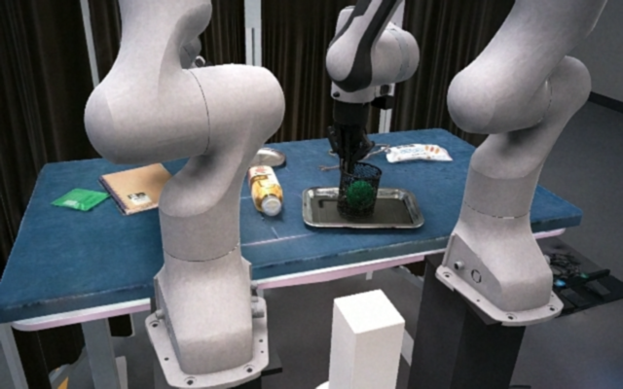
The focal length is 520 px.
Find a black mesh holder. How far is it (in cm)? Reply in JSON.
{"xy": [343, 205], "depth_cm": 114.0}
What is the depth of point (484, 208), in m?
0.850
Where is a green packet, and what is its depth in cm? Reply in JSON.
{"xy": [75, 201], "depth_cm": 112.9}
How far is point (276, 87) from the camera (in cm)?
68.0
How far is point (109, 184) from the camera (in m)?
1.199
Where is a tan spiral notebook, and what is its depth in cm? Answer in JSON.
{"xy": [142, 185], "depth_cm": 120.0}
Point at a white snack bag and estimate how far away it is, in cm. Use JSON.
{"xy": [435, 150], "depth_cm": 143.9}
